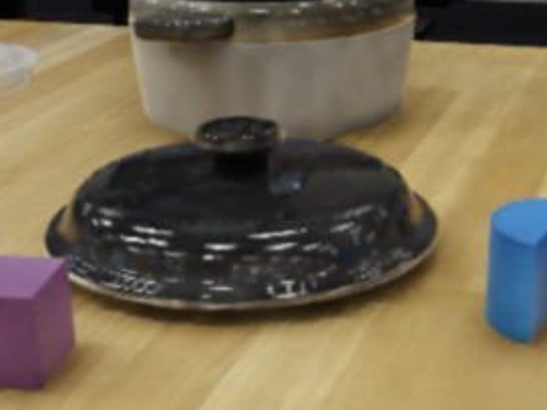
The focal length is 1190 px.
When the blue block at (523, 298) and the spot at (499, 63) are compared by distance to the camera, the closer is the blue block at (523, 298).
Taking depth into account, the blue block at (523, 298) and the spot at (499, 63) are 32.1 cm apart.
Of the purple block at (21, 320) and the black pot lid at (356, 232), the more remote from the camera is the black pot lid.
The spot at (316, 390) lies at roughly 28.9 cm from the camera.
As the crow flies, the purple block at (21, 320) to the black pot lid at (356, 232) is 10.1 cm.
Of the spot at (469, 254) and the spot at (515, 69), the one sitting further away is the spot at (515, 69).
